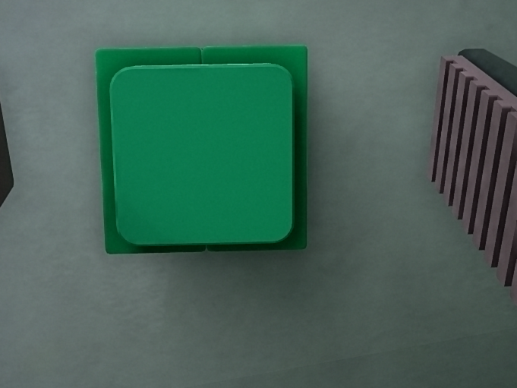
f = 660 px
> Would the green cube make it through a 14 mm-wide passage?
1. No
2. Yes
1. No
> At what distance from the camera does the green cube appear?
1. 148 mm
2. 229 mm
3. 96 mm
3. 96 mm
